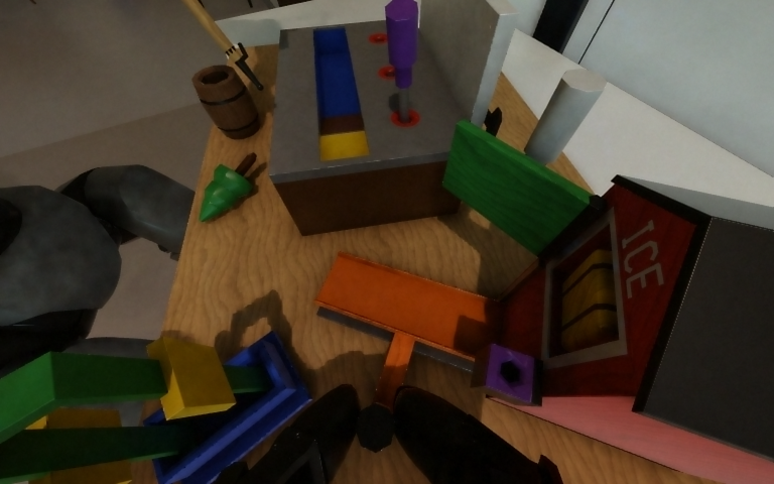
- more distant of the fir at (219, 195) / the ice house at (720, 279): fir
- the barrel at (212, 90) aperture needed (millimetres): 42
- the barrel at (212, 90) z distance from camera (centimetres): 22.3
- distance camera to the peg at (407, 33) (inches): 4.6
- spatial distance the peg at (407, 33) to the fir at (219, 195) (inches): 6.8
